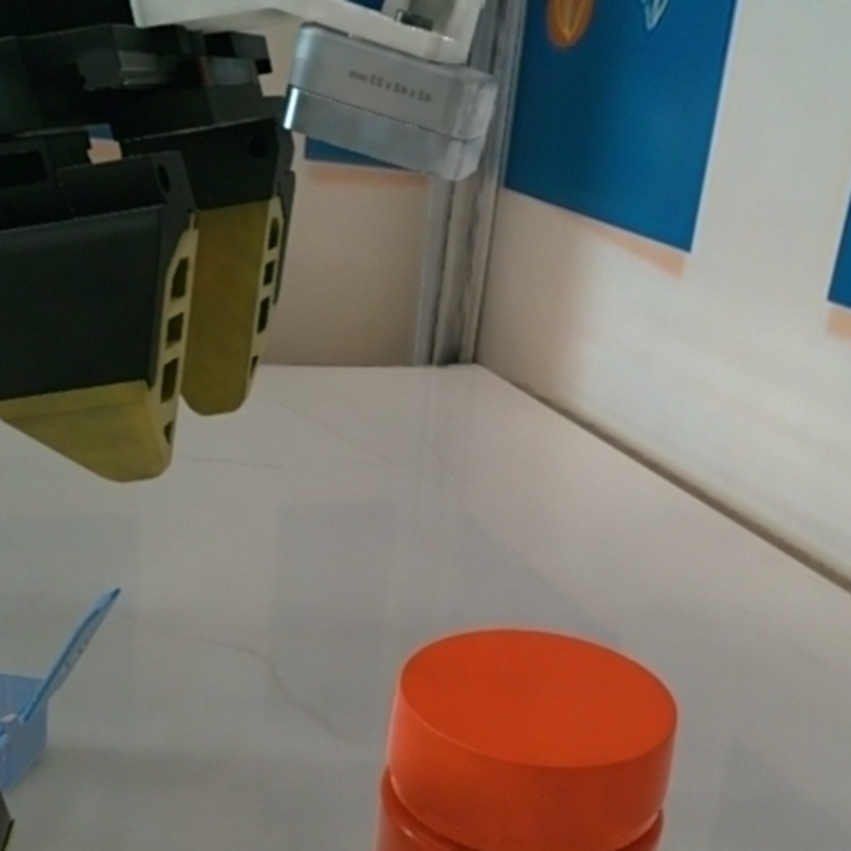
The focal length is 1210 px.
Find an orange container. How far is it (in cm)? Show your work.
Position in the image: (535, 705)
Endpoints: (391, 725), (672, 765)
Apparent size = sqrt((672 - 391)^2 + (765 - 725)^2) = 284 px
Physical size ≈ 4.9 cm
Distance = focal length * physical size / apparent size = 1210 * 4.9 / 284 = 20.9 cm
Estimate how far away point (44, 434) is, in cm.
27.0
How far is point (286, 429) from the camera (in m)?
0.714
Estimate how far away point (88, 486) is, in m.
0.583
